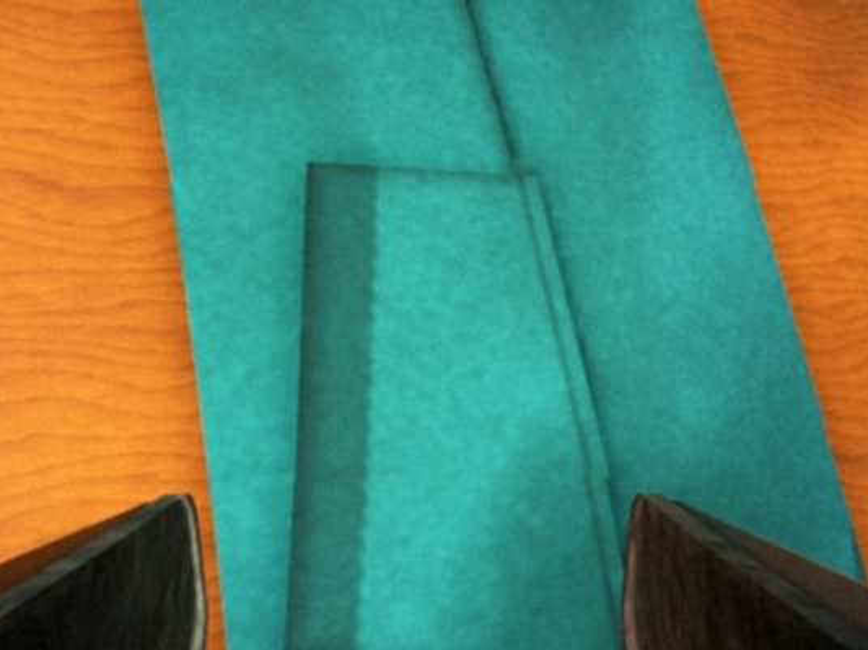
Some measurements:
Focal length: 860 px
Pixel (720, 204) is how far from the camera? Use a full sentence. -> In this image, the depth of pixel (720, 204) is roughly 25.2 centimeters.
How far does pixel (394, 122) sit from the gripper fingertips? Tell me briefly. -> Distance from the fingertips to pixel (394, 122): 15.4 centimeters.
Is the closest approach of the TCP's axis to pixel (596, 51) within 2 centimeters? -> no
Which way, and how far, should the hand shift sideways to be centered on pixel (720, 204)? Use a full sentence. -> In the left-right direction, pixel (720, 204) is displaced from the claw by 8.7 centimeters to the right.
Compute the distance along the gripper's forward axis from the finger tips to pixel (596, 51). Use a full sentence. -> Only counting the approach direction, pixel (596, 51) is forward of the fingertip plane by 19.8 centimeters.
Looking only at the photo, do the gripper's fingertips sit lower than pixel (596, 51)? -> Yes.
